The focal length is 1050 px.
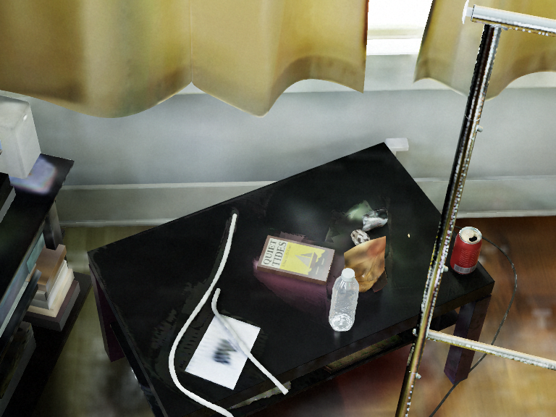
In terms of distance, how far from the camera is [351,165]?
115.26 inches

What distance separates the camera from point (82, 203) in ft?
10.627

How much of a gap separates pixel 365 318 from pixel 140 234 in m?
0.624

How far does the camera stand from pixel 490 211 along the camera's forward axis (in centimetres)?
337.9

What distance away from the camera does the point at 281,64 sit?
262.8 cm

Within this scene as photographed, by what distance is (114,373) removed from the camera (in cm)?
296.5

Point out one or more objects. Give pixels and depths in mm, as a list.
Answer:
- yellow book (277, 249): 2687 mm
- water bottle (341, 308): 2477 mm
- chrome clothes rack (423, 323): 2010 mm
- white paper card (225, 355): 2489 mm
- white rope (186, 392): 2406 mm
- orange snack bag (366, 274): 2603 mm

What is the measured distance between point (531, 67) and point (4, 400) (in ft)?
5.424

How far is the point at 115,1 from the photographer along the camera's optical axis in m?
2.374

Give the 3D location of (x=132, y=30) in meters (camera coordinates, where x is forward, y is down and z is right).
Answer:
(2.455, -0.415, -0.341)

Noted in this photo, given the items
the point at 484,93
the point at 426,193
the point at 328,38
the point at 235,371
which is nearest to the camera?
the point at 484,93

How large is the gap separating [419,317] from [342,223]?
79.9 centimetres

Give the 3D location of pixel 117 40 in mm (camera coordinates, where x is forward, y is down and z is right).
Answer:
(2463, -393, -376)

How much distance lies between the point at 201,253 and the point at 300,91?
544 mm

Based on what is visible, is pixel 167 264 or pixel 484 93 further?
pixel 167 264

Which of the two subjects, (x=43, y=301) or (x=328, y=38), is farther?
(x=43, y=301)

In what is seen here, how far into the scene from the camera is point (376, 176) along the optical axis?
290.4 centimetres

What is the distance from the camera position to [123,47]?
248.4 centimetres
